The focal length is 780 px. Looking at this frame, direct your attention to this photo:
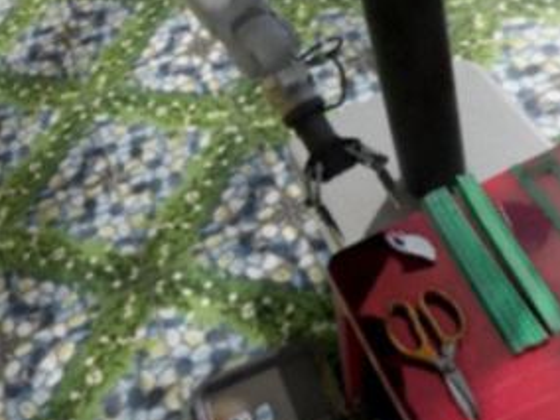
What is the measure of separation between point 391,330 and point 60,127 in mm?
1608

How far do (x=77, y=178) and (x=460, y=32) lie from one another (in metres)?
1.180

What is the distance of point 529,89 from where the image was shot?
6.647 feet

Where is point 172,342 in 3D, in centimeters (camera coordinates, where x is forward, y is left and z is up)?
(181.0, 24.9, -30.3)

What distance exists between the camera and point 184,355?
1779mm

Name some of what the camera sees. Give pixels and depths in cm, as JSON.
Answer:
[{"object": "long green strip", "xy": [533, 286], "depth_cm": 110.8}, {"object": "metal tray", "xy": [296, 367], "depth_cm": 169.0}, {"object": "scissors", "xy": [454, 383], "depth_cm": 104.6}]

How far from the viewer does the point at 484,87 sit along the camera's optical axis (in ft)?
5.547

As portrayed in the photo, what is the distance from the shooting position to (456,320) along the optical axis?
111.1 centimetres

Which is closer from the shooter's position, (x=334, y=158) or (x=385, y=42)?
(x=334, y=158)

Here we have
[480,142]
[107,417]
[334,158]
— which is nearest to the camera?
[334,158]

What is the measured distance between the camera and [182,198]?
6.853 ft

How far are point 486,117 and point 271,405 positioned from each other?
75.0 centimetres

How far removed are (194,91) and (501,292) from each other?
1.453 metres

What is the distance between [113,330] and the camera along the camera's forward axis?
1.872 metres

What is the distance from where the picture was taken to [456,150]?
1.464 meters

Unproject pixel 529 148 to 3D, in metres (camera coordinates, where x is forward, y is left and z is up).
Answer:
(1.557, -0.492, 0.122)

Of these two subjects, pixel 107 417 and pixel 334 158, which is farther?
pixel 107 417

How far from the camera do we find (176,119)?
2.297 meters
